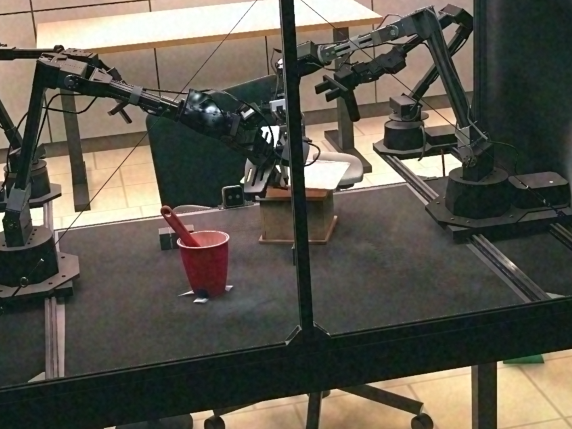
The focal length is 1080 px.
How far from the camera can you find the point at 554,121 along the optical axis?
2.290 m

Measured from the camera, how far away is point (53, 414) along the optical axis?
177.7 centimetres

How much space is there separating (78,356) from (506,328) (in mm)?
741

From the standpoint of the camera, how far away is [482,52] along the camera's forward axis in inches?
98.35

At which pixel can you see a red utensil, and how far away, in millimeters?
(190, 239), 2031 millimeters

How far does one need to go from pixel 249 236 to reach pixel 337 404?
0.964 meters

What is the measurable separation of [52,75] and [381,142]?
1100 mm

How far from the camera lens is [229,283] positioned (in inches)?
82.68

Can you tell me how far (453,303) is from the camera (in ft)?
6.401

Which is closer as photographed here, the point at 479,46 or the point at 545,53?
the point at 545,53

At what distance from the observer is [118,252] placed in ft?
7.504

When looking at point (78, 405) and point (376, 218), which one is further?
point (376, 218)

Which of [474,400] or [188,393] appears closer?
[188,393]

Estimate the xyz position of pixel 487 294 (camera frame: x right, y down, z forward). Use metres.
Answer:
(0.368, 0.146, 1.975)

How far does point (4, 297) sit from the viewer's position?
6.637ft

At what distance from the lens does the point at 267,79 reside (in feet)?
10.033

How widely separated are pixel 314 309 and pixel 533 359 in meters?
1.475

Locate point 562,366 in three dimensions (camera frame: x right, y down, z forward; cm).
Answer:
(82.7, 45.3, 322.8)

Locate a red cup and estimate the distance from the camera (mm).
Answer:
(207, 283), 2020 mm
